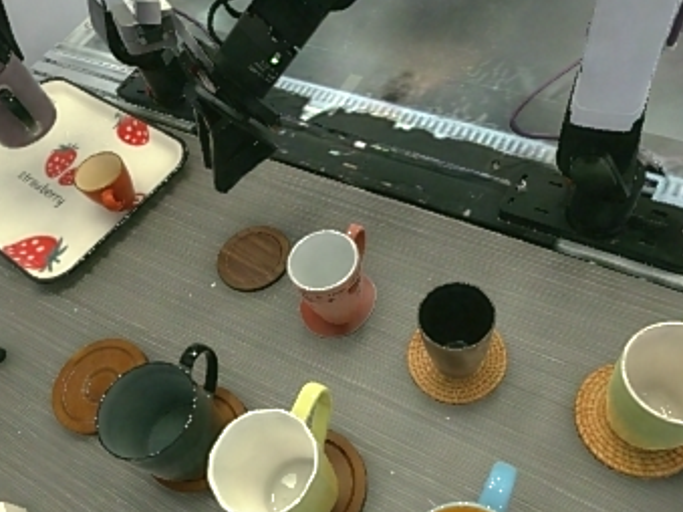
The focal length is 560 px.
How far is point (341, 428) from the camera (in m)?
0.542
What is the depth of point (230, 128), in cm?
52.7
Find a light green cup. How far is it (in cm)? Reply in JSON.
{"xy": [663, 363], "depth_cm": 46.8}
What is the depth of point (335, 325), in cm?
59.3
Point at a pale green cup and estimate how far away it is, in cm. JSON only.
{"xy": [295, 494], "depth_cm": 50.1}
